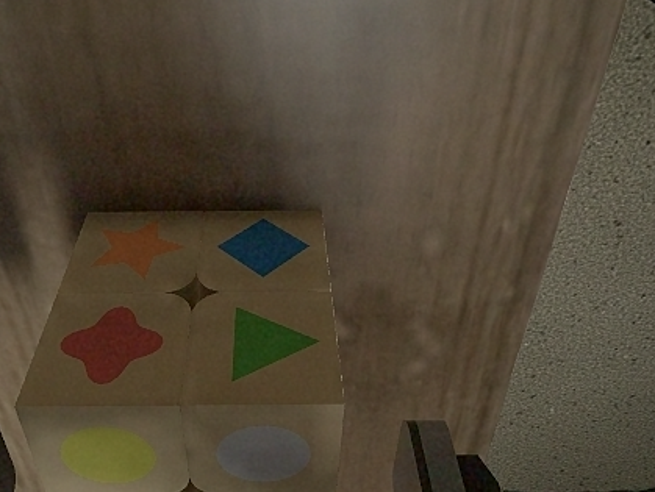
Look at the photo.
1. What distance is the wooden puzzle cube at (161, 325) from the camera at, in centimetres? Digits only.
10.9
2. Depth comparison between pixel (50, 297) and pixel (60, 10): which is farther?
pixel (50, 297)
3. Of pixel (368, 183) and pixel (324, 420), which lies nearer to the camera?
pixel (324, 420)
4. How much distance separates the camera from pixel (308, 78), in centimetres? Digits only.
11.8
